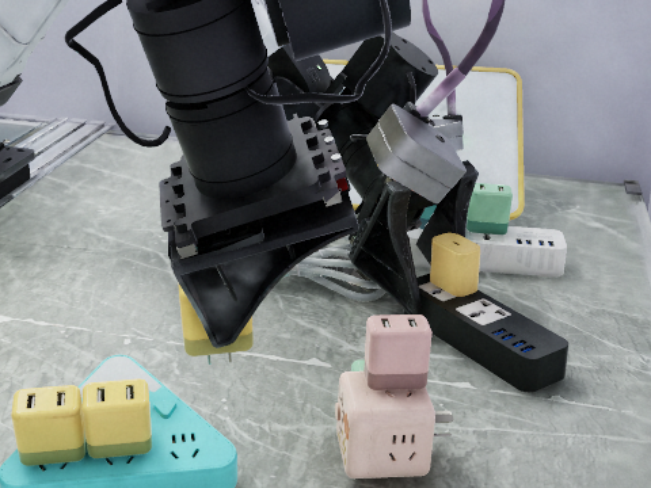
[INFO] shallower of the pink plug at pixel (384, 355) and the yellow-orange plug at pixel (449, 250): The pink plug.
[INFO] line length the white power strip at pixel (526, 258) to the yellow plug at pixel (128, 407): 19.1 inches.
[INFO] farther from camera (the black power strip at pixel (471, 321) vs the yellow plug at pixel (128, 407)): The black power strip.
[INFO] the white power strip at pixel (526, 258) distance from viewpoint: 35.6 inches.
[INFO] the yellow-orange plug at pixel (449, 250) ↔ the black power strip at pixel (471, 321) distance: 2.7 inches.
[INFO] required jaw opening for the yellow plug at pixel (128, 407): 1.6 inches.
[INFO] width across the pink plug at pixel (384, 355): 1.7 inches.
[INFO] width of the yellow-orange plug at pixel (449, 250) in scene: 1.7 inches.
